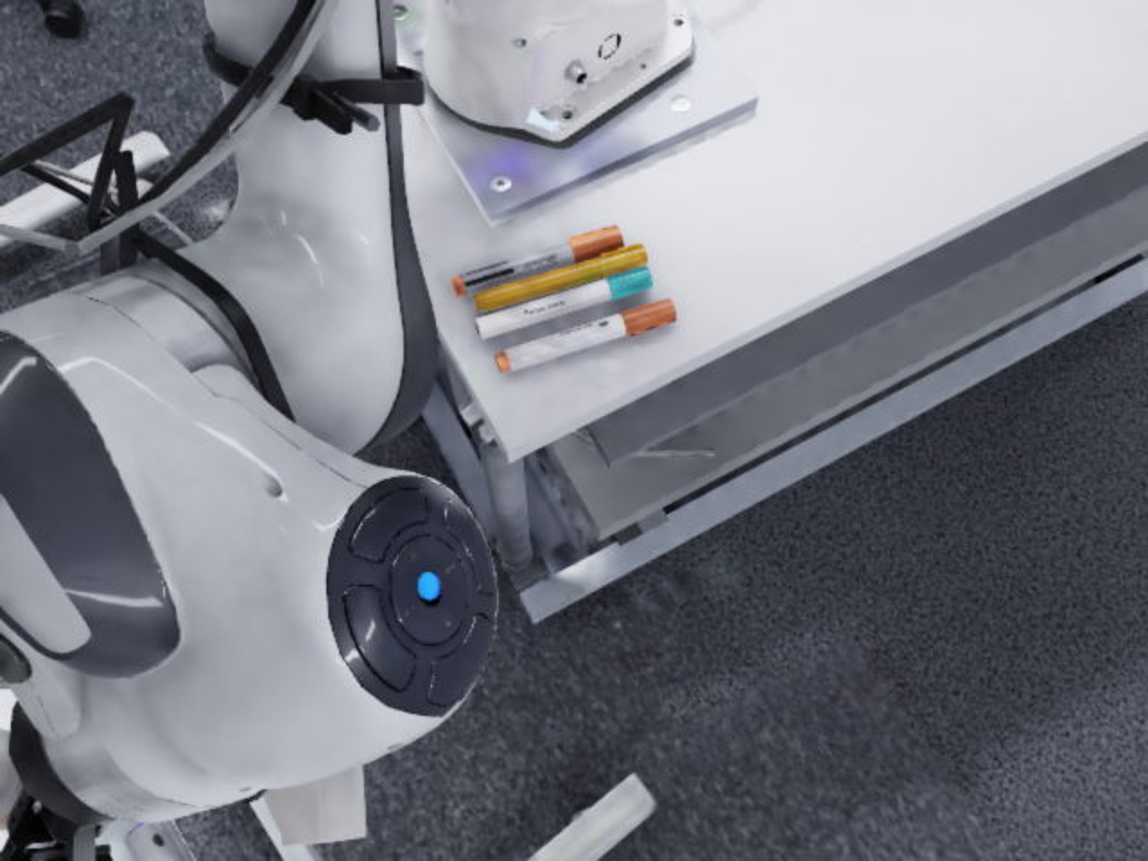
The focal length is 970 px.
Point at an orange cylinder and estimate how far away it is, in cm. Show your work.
Pixel: (567, 277)
Endpoints: (473, 304), (600, 267)
Span in the image = sqrt((600 - 473)**2 + (304 - 267)**2) = 132 px
Physical span ~ 10.2 cm
Depth = focal length * physical span / span in the image = 970 * 10.2 / 132 = 75.0 cm
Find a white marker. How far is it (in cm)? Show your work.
Pixel: (549, 305)
Endpoints: (477, 329), (609, 288)
Span in the image = sqrt((609 - 477)**2 + (329 - 288)**2) = 138 px
Physical span ~ 10.6 cm
Depth = focal length * physical span / span in the image = 970 * 10.6 / 138 = 74.5 cm
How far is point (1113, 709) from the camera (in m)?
1.376
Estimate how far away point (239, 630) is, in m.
0.266
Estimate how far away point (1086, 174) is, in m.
1.032
